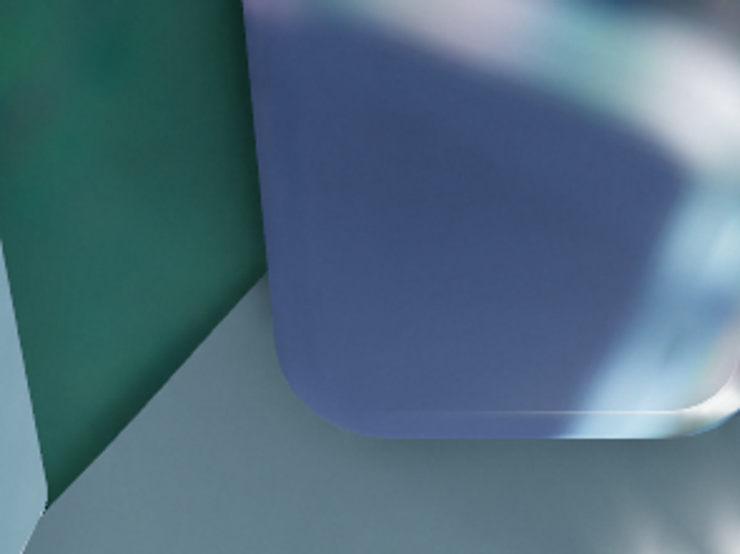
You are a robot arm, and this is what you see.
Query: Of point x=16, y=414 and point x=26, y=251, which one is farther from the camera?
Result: The more distant is point x=26, y=251.
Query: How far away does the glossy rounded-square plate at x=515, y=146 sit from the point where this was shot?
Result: Somewhere near 92 mm.
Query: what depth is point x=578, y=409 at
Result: It's roughly 101 mm from the lens.
